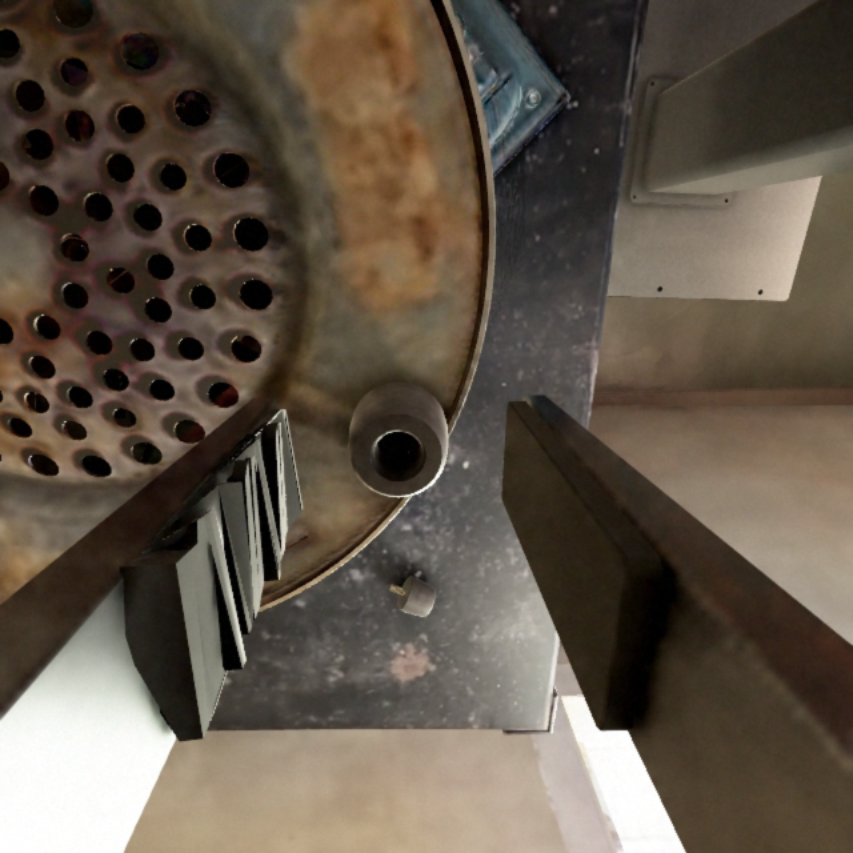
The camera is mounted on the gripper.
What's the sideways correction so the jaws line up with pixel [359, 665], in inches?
1.2 in to the left
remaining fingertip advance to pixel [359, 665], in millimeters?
Roughly 176 mm
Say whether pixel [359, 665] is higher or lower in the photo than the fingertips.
Lower
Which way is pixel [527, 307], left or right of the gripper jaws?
Right
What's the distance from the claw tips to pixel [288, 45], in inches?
Roughly 2.9 in
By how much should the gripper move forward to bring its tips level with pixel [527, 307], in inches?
Roughly 7.1 in
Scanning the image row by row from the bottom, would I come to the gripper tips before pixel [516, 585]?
No
